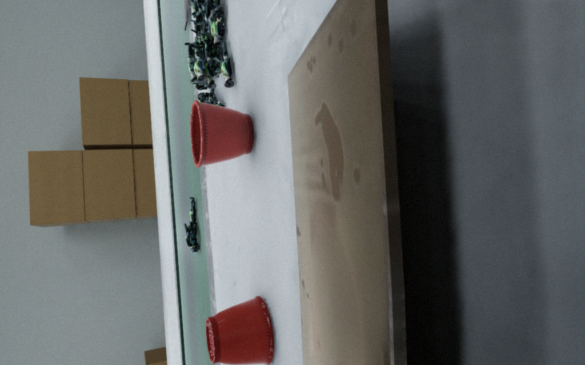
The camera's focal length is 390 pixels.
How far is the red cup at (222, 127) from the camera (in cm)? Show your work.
Real size ≈ 3.1 cm
Opposite edges: (222, 106), (222, 161)
Size in pixels = 161 − 106 = 55 px
Distance from the camera = focal length × real size / size in pixels = 390 × 3.1 / 55 = 22.0 cm
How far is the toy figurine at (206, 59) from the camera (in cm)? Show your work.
Real size ≈ 3.7 cm
Opposite edges: (202, 38), (212, 88)
Size in pixels = √((212 − 202)² + (88 − 38)²) = 51 px
Distance from the camera = focal length × real size / size in pixels = 390 × 3.7 / 51 = 28.3 cm
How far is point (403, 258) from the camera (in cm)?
10.9
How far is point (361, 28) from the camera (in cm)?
8.3
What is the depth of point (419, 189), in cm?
10.2
